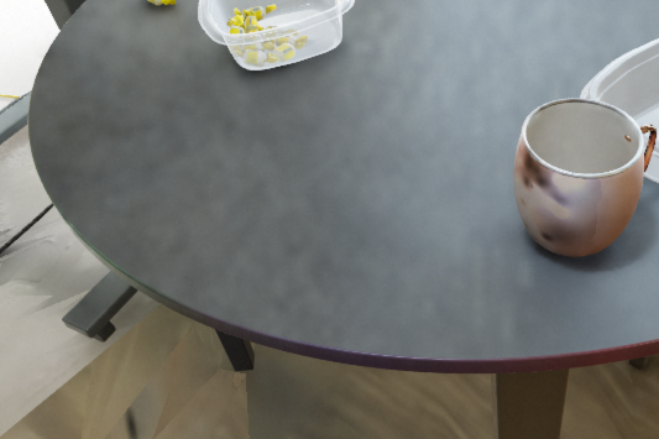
Compared to 60 mm, is the copper mug at 575,202 wider? Reply YES or NO. YES
What is the distance between the camera and the copper mug at 575,202? ~515 mm
